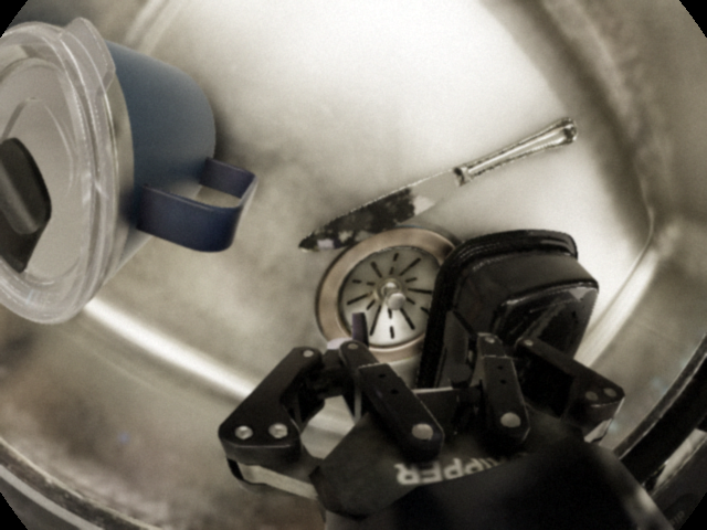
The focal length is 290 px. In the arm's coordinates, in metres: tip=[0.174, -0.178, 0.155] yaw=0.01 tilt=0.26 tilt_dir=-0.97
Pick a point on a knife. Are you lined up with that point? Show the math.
Knife: pixel (407, 209)
Going straight down, the gripper lands at: (381, 279)
Gap right in the image ≈ 0.006 m
Gap up in the image ≈ 0.063 m
Image right, in the arm's axes = (cos(yaw), sin(yaw)) = (cos(0.01), sin(0.01)) = (1.000, 0.010)
Image up, in the arm's axes = (-sin(yaw), cos(yaw)) = (-0.010, 1.000)
Move = gap right · image right + gap up · image up = 0.006 · (1.000, 0.010) + 0.063 · (-0.010, 1.000) = (0.005, 0.063) m
New position = tip + move = (0.174, -0.178) + (0.005, 0.063) = (0.179, -0.115) m
Length of the move = √(0.005² + 0.063²) = 0.063 m
Lined up (within 0.02 m)? 0.063 ≥ 0.02, so no
